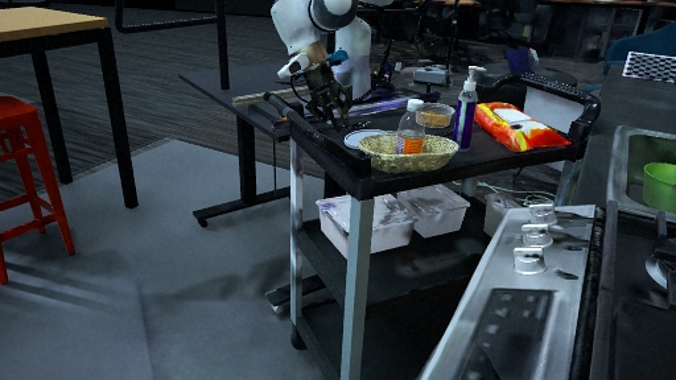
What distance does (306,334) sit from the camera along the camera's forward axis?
1.594 meters

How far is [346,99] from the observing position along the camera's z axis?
125.4 centimetres

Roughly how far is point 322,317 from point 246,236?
84.2 cm

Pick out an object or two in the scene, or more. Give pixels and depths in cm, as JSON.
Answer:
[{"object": "purple pump bottle", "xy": [468, 102], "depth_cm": 121.7}, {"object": "high table", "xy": [42, 27], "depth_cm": 199.0}, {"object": "clear bottle", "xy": [415, 140], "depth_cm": 112.6}, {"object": "red stool", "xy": [23, 114], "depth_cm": 189.7}, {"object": "chequered board", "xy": [656, 63], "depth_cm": 195.1}, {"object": "basket", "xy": [396, 165], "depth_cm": 111.1}]

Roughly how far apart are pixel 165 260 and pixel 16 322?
58.6cm

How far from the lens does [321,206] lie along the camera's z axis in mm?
1496

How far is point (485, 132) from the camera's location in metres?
1.415

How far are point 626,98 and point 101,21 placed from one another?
2091mm

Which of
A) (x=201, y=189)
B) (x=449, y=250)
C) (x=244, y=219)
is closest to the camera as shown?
(x=449, y=250)

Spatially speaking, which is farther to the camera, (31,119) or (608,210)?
(31,119)

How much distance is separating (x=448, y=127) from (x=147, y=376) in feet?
4.049

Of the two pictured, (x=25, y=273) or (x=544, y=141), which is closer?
(x=544, y=141)

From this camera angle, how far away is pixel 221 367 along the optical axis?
1687 millimetres

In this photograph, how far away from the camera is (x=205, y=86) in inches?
75.82

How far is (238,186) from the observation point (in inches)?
113.59

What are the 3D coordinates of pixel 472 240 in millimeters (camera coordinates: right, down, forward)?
(408, 155, 1544)

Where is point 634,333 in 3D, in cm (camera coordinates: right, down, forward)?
(29.3, 14.1, 50.0)

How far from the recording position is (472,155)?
1.266m
